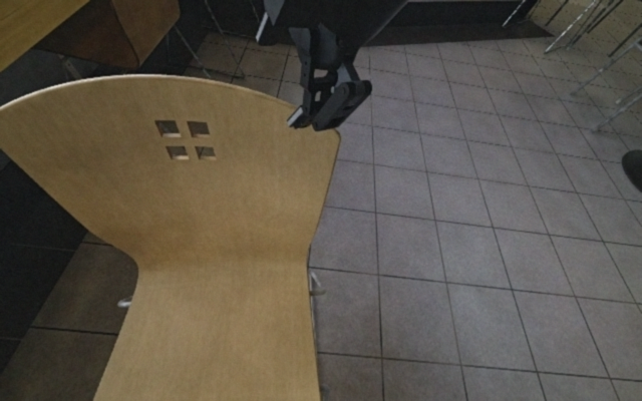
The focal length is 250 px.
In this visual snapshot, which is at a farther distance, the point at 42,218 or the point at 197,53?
the point at 197,53

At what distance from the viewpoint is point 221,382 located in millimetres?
466

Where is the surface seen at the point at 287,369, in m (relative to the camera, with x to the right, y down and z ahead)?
(-0.065, 0.328, 0.490)

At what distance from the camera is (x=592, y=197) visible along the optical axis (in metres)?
1.45

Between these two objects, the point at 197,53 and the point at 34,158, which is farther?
the point at 197,53

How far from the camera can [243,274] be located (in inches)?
23.00

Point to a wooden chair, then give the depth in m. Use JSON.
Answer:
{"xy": [103, 161], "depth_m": 0.352}

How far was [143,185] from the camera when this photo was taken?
0.40 meters

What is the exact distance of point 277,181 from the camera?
1.349 feet

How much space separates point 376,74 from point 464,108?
2.148ft

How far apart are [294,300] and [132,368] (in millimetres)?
317

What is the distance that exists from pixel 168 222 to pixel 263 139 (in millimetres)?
258

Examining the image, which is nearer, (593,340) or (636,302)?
(593,340)

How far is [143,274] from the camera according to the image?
0.56 metres

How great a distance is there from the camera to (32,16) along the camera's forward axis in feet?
1.87

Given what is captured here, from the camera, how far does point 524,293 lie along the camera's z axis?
3.617 ft

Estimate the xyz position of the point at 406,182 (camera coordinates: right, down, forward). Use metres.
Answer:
(0.455, -0.093, 1.338)

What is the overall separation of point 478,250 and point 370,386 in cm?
77.0
